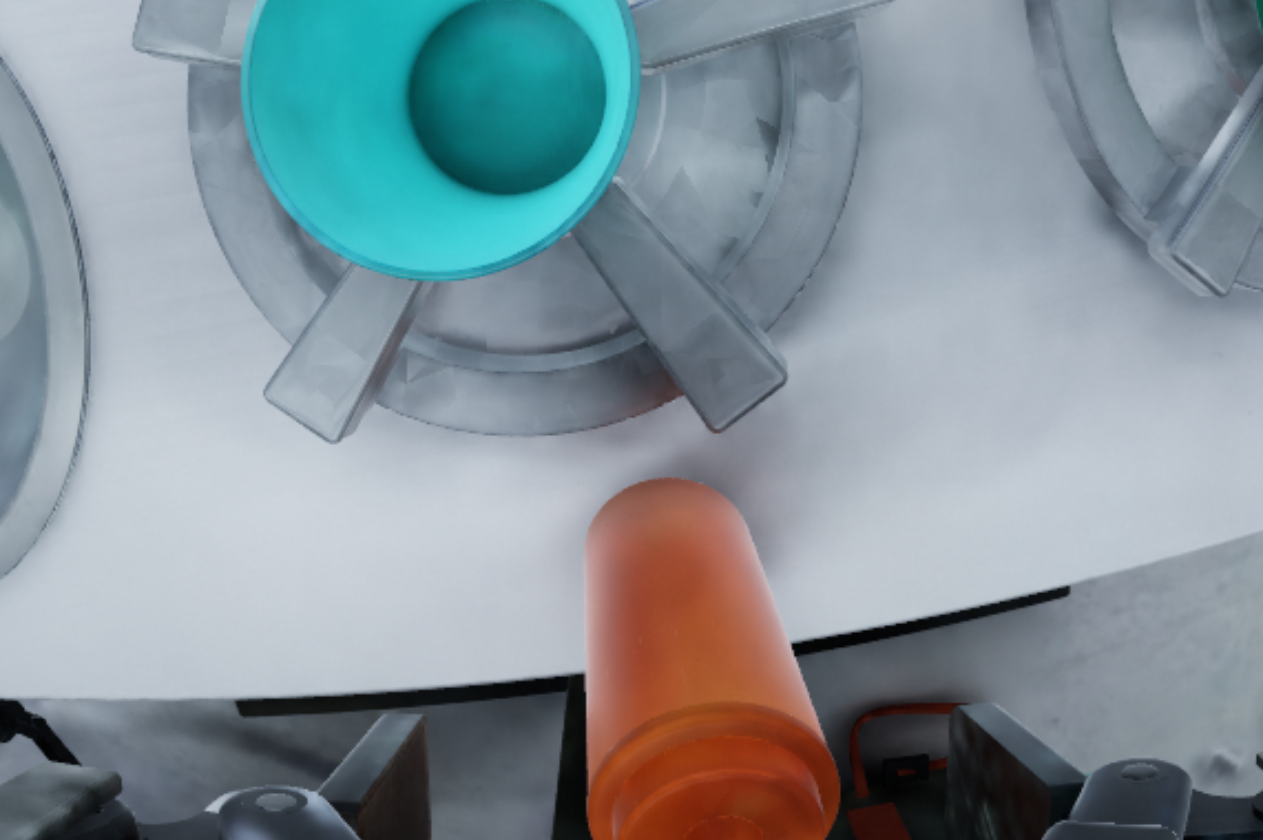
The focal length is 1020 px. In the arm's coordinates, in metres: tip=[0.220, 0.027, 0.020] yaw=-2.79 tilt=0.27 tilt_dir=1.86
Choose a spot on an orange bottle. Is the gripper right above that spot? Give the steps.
Orange bottle: pixel (653, 631)
Going straight down, the gripper lands at: (680, 576)
Error right in the image ~ -0.006 m
Error up in the image ~ 0.018 m (measured parallel to the ground, though from here the point appears below the landing spot)
Image right, in the arm's axes = (cos(yaw), sin(yaw)) = (cos(-2.79), sin(-2.79)) = (-0.939, -0.344)
Image up, in the arm's axes = (-sin(yaw), cos(yaw)) = (0.344, -0.939)
Move = error right * image right + error up * image up = -0.006 * (-0.939, -0.344) + 0.018 * (0.344, -0.939) = (0.012, -0.015) m
New position = tip + move = (0.220, 0.027) + (0.012, -0.015) = (0.232, 0.012) m
Length of the move = sqrt(0.012**2 + (-0.015)**2) = 0.019 m
Lined up (within 0.02 m)? 0.019 < 0.02, so yes
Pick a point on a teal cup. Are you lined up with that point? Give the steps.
Teal cup: pixel (403, 21)
Going straight down, the gripper lands at: (680, 576)
Error right in the image ~ -0.048 m
Error up in the image ~ 0.111 m
Image right, in the arm's axes = (cos(yaw), sin(yaw)) = (cos(-2.79), sin(-2.79)) = (-0.939, -0.344)
Image up, in the arm's axes = (-sin(yaw), cos(yaw)) = (0.344, -0.939)
Move = error right * image right + error up * image up = -0.048 * (-0.939, -0.344) + 0.111 * (0.344, -0.939) = (0.083, -0.088) m
New position = tip + move = (0.220, 0.027) + (0.083, -0.088) = (0.303, -0.061) m
Length of the move = sqrt(0.083**2 + (-0.088)**2) = 0.121 m
Lined up (within 0.02 m)? 0.121 >= 0.02, so no
